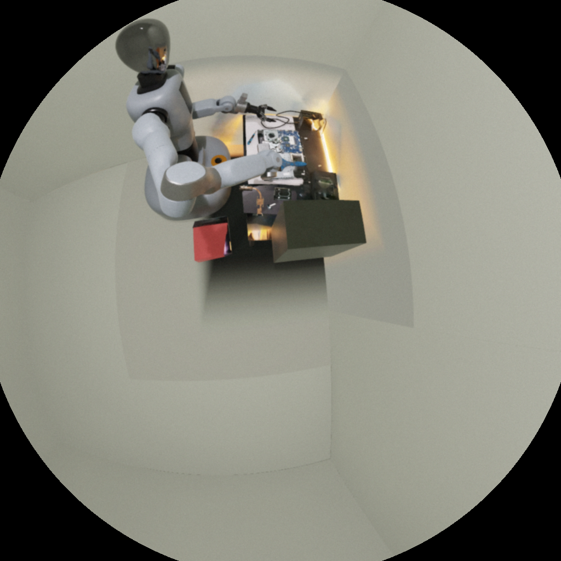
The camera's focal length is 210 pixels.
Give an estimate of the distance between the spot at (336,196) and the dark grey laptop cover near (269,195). The distance is about 35.5 cm.
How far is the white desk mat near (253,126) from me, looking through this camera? I'd estimate 100.0 cm.
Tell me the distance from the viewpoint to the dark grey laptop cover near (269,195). The dark grey laptop cover near (269,195) sits about 99.0 cm away.
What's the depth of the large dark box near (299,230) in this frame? Depth: 66.3 cm.
